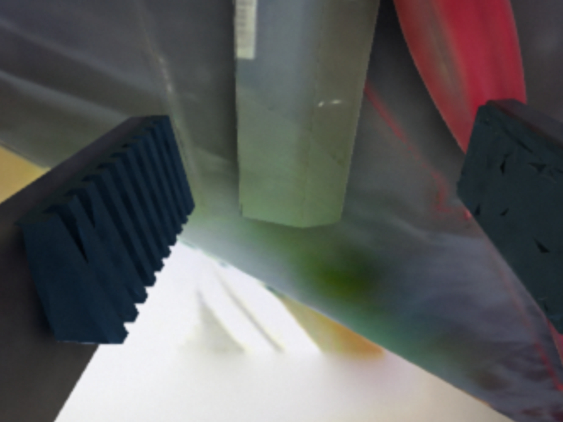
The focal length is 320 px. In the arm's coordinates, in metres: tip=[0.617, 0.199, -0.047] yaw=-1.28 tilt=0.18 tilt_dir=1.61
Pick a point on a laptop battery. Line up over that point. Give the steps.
Laptop battery: pixel (292, 49)
Spot straight below the gripper: (339, 106)
Offset right in the picture ≈ -0.015 m
Offset up in the picture ≈ 0.020 m
Picture right, in the arm's axes = (cos(yaw), sin(yaw)) = (cos(-1.28), sin(-1.28)) = (0.287, -0.958)
Picture up, in the arm's axes = (-sin(yaw), cos(yaw)) = (0.958, 0.287)
Move = offset right · picture right + offset up · picture up = -0.015 · (0.287, -0.958) + 0.020 · (0.958, 0.287) = (0.015, 0.020) m
New position = tip + move = (0.617, 0.199) + (0.015, 0.020) = (0.632, 0.219) m
Distance to move = √(0.015² + 0.020²) = 0.025 m
Lined up before the move (within 0.02 m)? 0.025 ≥ 0.02, so no
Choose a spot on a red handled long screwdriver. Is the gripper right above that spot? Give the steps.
Red handled long screwdriver: pixel (460, 5)
Spot straight below the gripper: (339, 106)
Offset right in the picture ≈ 0.033 m
Offset up in the picture ≈ 0.029 m
Picture right, in the arm's axes = (cos(yaw), sin(yaw)) = (cos(-1.28), sin(-1.28)) = (0.287, -0.958)
Picture up, in the arm's axes = (-sin(yaw), cos(yaw)) = (0.958, 0.287)
Move = offset right · picture right + offset up · picture up = 0.033 · (0.287, -0.958) + 0.029 · (0.958, 0.287) = (0.037, -0.023) m
New position = tip + move = (0.617, 0.199) + (0.037, -0.023) = (0.654, 0.176) m
Distance to move = √(0.037² + (-0.023)²) = 0.044 m
Lined up (within 0.02 m)? 0.044 ≥ 0.02, so no
